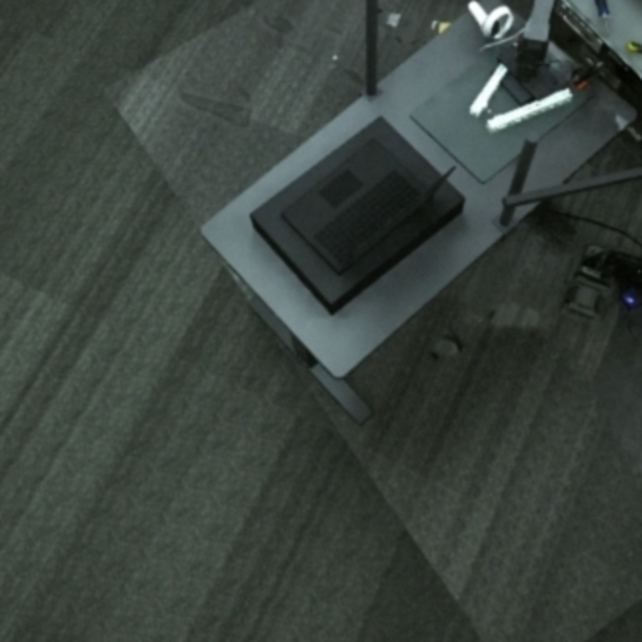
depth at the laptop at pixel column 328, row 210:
2.41 metres.
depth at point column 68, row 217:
3.40 metres.
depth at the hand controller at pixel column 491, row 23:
2.61 metres.
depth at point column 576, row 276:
3.21 metres.
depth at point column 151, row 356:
3.20 metres.
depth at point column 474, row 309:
3.20 metres.
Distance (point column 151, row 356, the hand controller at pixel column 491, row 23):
1.63 metres.
